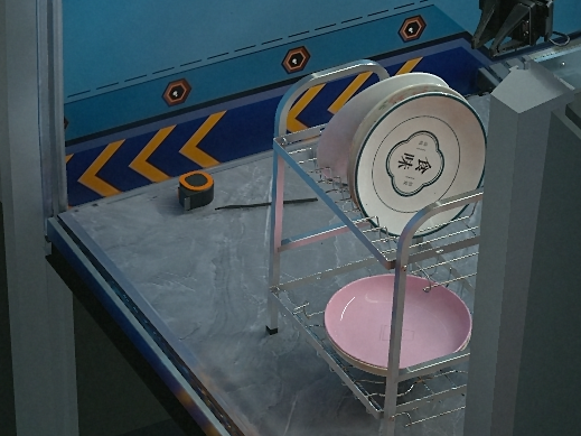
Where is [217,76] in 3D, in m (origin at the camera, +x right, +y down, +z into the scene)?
(-0.106, -0.205, 5.070)

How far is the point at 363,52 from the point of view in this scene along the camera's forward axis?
5181 mm

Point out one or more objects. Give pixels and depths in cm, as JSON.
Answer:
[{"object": "silver dish rack", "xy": [273, 289], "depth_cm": 470.9}]

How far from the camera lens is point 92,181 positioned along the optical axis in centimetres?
506.0

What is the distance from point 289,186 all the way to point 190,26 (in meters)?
0.274

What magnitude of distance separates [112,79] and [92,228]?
0.215 meters

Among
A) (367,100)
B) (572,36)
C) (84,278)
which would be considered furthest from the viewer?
(572,36)

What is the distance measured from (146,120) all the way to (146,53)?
11.6cm

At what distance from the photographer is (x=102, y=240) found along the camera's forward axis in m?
4.933

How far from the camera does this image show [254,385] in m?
4.677

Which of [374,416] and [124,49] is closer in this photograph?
[374,416]

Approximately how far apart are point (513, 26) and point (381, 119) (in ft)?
0.961

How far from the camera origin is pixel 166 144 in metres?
5.092

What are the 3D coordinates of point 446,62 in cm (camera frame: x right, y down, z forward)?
(23.5, -23.5, 527.4)

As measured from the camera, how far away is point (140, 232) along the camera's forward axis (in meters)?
4.947

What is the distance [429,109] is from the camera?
14.631 ft

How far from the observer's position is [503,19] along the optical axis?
4665mm

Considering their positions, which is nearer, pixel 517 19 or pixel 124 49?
pixel 517 19
